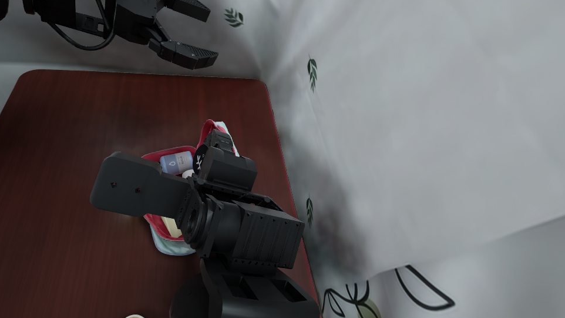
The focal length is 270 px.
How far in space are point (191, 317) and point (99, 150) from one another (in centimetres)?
52.9

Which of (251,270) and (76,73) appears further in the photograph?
(76,73)

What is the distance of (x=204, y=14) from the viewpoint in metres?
0.520

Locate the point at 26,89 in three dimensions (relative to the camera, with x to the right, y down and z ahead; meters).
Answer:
(-0.619, -0.167, 0.637)

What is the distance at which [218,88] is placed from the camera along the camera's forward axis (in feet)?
2.584

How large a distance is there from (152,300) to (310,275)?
0.290 metres

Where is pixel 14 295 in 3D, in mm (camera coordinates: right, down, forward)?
(-425, 216, 421)

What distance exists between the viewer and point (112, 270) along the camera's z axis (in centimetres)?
47.1

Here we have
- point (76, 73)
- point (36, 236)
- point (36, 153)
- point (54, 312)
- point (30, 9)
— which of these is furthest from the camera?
point (76, 73)

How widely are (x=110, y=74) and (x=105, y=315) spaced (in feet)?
1.933

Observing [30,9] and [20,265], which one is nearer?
[30,9]

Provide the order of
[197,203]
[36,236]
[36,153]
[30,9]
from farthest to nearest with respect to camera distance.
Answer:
[36,153] > [36,236] > [30,9] > [197,203]

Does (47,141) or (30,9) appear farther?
(47,141)

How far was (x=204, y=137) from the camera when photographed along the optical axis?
0.614m

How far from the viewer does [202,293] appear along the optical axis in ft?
0.756

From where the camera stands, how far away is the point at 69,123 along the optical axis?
613 millimetres

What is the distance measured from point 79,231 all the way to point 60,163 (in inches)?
6.48

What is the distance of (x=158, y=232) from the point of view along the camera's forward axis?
19.00 inches

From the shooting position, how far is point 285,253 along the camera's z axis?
0.235 m

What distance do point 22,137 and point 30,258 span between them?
27.8 cm

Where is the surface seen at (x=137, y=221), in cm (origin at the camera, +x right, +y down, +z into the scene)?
(-28.6, 12.3, 52.7)

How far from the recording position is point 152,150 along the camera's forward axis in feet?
2.042

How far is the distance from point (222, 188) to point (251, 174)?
0.041 meters
